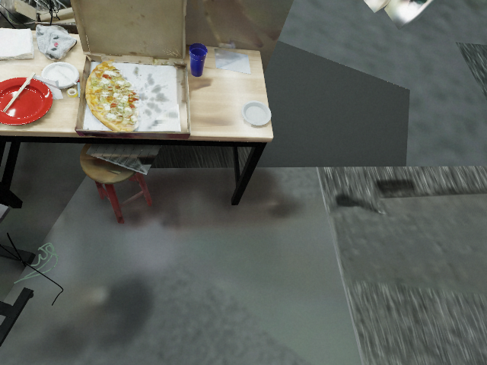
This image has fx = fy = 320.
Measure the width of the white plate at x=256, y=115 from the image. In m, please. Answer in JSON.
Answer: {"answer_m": 0.15}
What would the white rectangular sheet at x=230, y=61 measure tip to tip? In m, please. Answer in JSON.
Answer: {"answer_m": 0.19}
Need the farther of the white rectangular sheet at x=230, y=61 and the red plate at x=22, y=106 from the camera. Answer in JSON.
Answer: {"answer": "white rectangular sheet"}
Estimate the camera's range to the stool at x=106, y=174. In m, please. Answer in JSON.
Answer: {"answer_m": 1.67}
